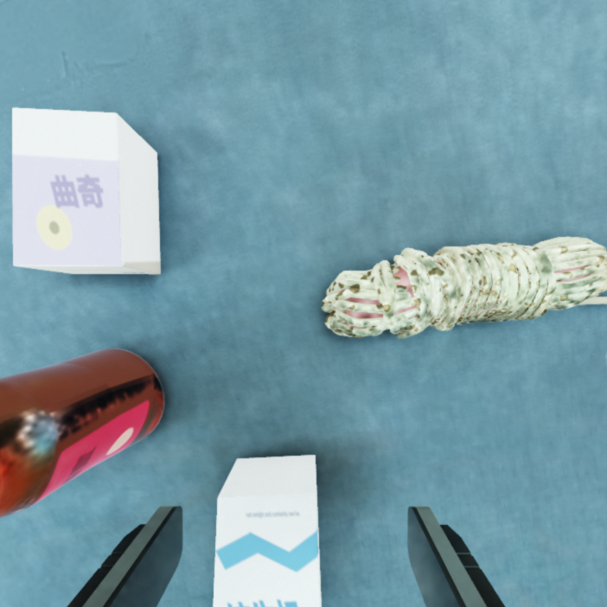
(1) Estimate how far the spot at pixel 527,574 lies from the honey bottle located at 27,457 in the physical scene.
(1) 8.3cm
(2) 31.2cm
(3) 60.3cm
(4) 16.1cm
Solution: 2
(2) Which is nearer in depth, the spot at pixel 4,4 or the honey bottle located at 27,457?
(1) the spot at pixel 4,4
(2) the honey bottle located at 27,457
Solution: 2
(3) The spot at pixel 434,414 is less than 10cm from camera, true?
(1) Yes
(2) No
Solution: 2
(4) Depth to the spot at pixel 152,303, please.
(1) 35.5cm
(2) 18.9cm
Solution: 2
(5) The spot at pixel 380,59 is how far from the camera?
(1) 9.7cm
(2) 18.4cm
Solution: 2
(6) I want to know how far the spot at pixel 394,22 is from the camera.
(1) 18.4cm
(2) 30.7cm
Solution: 1
(7) distance camera the spot at pixel 527,574
(1) 17.5cm
(2) 26.6cm
Solution: 1
(8) Say the depth of the spot at pixel 167,188.
(1) 18.9cm
(2) 8.9cm
(3) 40.2cm
Solution: 1
